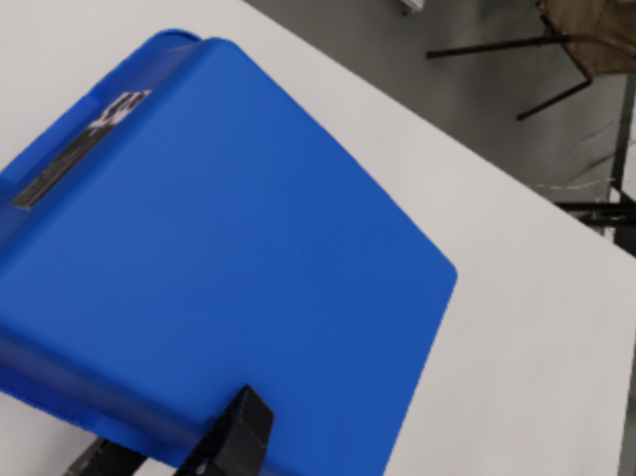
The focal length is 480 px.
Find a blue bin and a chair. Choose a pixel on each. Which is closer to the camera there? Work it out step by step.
Blue bin: at (152, 185), depth ≈ 25.0 cm
Chair: at (614, 31), depth ≈ 166.2 cm
Compare the depths: 25.0 < 166.2
Answer: blue bin
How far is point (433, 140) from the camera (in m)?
0.621
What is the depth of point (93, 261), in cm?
22.7
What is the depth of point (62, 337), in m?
0.215
